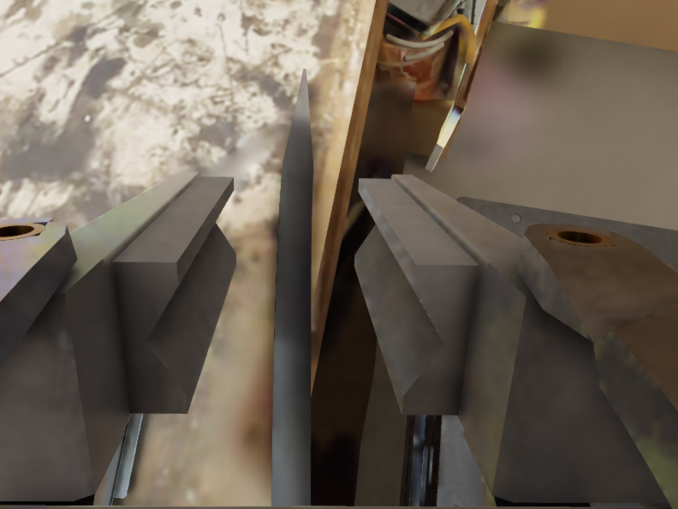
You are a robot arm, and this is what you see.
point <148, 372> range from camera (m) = 0.06
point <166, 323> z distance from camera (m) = 0.07
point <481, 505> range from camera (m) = 0.40
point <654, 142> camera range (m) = 1.06
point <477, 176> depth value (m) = 0.99
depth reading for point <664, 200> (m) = 1.01
